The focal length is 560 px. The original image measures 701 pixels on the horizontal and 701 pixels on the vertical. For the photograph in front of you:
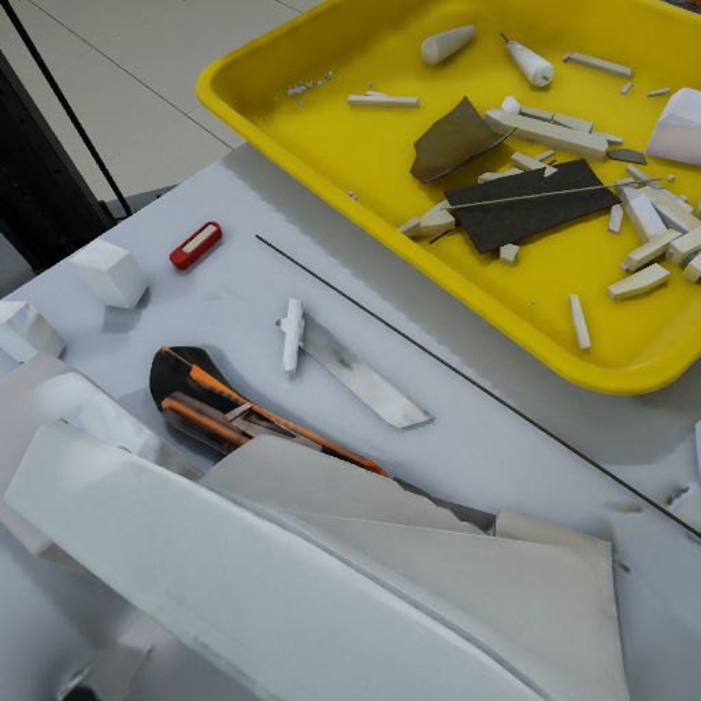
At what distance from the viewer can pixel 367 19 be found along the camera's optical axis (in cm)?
44.0

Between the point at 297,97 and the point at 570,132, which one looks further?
the point at 297,97

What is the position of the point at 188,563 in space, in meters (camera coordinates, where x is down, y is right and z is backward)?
(0.061, -0.046, -0.159)

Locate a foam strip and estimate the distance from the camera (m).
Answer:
[377, 102], 0.404 m

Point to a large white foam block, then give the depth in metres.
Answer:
(375, 605), 0.152 metres

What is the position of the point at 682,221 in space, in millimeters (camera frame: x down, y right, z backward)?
(-72, 186, -312)

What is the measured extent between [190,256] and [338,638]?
254mm

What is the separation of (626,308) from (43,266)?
2.939ft

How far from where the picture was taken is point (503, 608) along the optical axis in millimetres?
178

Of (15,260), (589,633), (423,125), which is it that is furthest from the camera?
(15,260)

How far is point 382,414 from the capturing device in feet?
0.907

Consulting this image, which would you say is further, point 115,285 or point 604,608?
point 115,285

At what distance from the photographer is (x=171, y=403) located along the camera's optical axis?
0.274 metres

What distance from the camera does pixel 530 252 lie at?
1.050 ft

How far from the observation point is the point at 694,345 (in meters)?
0.237

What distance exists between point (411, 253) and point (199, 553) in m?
0.177

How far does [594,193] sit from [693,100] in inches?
3.18

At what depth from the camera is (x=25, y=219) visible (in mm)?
869

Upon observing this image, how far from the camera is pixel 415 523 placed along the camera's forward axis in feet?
0.730
